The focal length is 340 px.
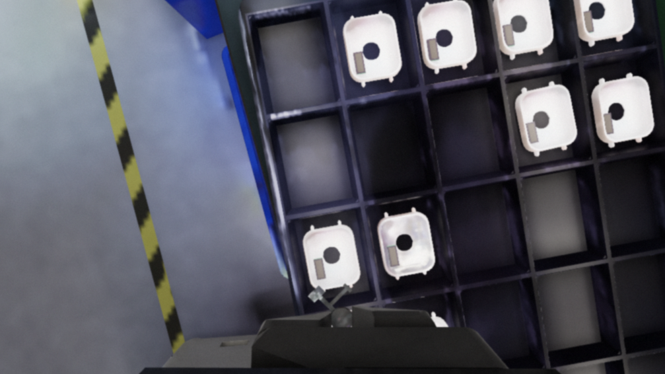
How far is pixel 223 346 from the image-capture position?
0.961 meters

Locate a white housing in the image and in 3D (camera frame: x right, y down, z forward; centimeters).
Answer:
[407,262], at (5.8, 5.8, 25.9)

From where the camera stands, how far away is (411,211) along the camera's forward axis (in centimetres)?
25.9

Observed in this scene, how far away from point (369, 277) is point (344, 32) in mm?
183

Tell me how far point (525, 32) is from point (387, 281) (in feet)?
0.710

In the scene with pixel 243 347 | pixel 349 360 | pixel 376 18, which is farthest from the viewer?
pixel 243 347

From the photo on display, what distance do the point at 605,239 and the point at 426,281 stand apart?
133 mm

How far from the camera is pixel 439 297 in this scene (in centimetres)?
26.2

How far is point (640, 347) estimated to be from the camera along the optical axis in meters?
0.253

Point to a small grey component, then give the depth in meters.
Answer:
[343,317], 0.179 meters

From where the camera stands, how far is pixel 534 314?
251 millimetres

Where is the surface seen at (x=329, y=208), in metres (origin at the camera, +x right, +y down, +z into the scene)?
(-0.002, 0.016, 0.244)

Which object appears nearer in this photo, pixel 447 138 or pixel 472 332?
pixel 472 332

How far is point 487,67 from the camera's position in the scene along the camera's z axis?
0.825 ft

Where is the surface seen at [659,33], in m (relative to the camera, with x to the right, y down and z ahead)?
(0.235, -0.110, 0.240)

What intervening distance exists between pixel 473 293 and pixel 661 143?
177 mm

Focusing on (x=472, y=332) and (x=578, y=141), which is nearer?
(x=472, y=332)

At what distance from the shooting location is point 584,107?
0.795ft

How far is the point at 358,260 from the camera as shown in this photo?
0.261m
